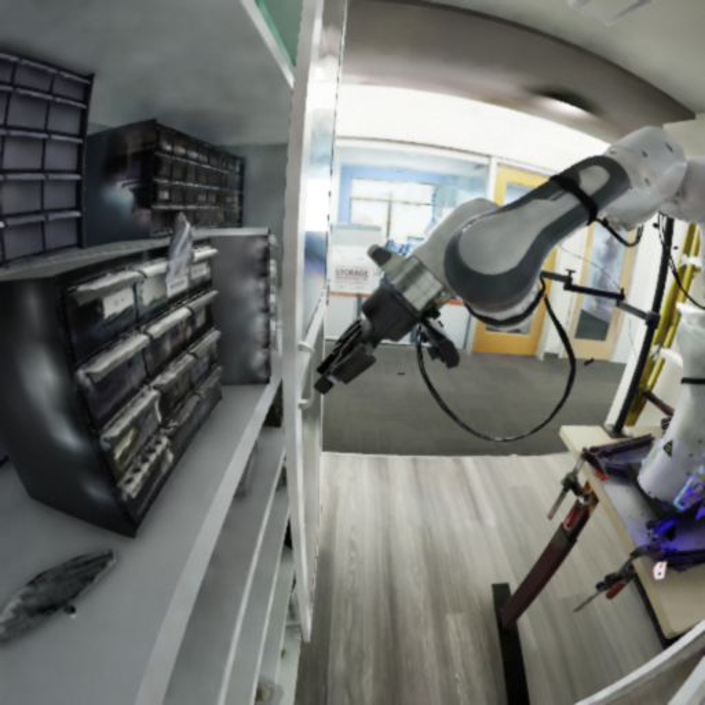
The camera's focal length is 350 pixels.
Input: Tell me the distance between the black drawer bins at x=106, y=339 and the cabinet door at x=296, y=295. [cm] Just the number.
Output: 29.0
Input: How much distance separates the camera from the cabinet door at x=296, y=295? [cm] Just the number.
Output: 44.8
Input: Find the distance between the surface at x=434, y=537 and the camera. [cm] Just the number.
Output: 148.3
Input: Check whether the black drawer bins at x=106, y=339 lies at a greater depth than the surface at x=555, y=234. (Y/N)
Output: N
